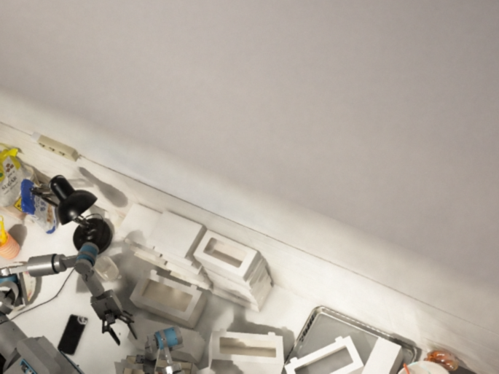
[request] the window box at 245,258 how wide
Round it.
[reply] about 0.1 m
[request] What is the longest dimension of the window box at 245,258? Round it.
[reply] about 0.2 m
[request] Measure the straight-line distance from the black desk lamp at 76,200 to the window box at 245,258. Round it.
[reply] about 0.6 m
